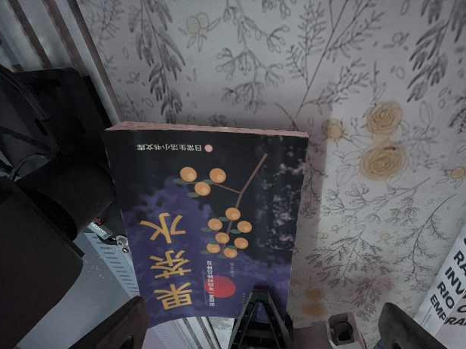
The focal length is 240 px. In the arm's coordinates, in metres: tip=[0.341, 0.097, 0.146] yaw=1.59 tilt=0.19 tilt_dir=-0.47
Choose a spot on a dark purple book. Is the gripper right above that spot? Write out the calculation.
Dark purple book: at (192, 212)
Going straight down, the gripper lands at: (275, 175)
Gap right in the picture ≈ -0.068 m
Gap up in the picture ≈ -0.037 m
Picture right, in the arm's axes = (cos(yaw), sin(yaw)) = (cos(1.59), sin(1.59)) = (-0.019, 1.000)
Picture up, in the arm's axes = (-sin(yaw), cos(yaw)) = (-1.000, -0.019)
Move = gap right * picture right + gap up * picture up = -0.068 * (-0.019, 1.000) + (-0.037) * (-1.000, -0.019) = (0.038, -0.067) m
New position = tip + move = (0.341, 0.097) + (0.038, -0.067) = (0.379, 0.030) m
Length of the move = sqrt(0.038^2 + (-0.067)^2) = 0.077 m
Lined up (within 0.02 m)? 0.077 >= 0.02, so no
